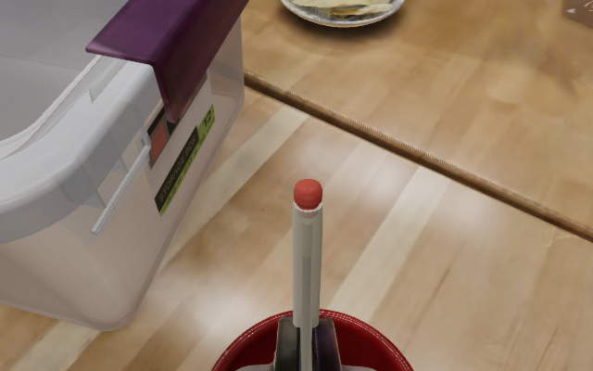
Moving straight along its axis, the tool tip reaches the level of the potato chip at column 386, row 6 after 342 millimetres.
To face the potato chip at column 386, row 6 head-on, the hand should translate 91 millimetres right and 194 millimetres up.
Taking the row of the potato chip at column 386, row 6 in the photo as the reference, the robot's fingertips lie below it.
